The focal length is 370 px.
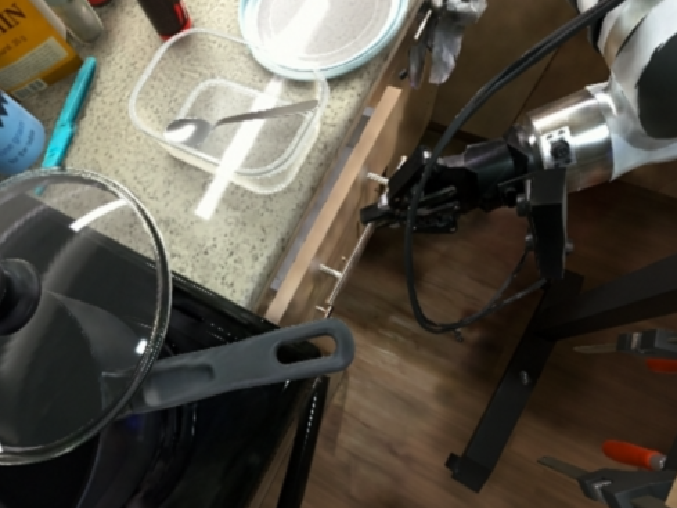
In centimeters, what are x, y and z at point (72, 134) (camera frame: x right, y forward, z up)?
(-32.8, 43.1, 14.2)

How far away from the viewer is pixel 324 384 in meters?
0.348

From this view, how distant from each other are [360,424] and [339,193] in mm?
891

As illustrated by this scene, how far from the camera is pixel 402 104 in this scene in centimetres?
80.7

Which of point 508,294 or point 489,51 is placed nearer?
point 489,51

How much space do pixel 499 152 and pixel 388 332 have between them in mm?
858

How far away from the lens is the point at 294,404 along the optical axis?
28.1 cm

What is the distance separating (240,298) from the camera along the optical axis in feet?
1.181

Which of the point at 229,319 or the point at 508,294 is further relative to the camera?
the point at 508,294

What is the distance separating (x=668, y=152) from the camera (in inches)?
14.71

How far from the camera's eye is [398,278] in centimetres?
124.3

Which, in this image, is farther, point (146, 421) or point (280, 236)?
point (280, 236)

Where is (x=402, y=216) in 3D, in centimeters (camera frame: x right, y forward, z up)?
(6.8, 46.9, 3.8)

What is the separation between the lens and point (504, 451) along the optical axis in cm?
106.9

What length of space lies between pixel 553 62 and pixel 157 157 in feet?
3.011

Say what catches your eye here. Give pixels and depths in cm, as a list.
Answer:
- round plastic lid (338, 21): 45.5 cm
- spoon (182, 130): 42.0 cm
- small dark sauce bottle (162, 11): 42.9 cm

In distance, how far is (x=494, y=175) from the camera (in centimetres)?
40.2

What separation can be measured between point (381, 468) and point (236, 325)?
97.7cm
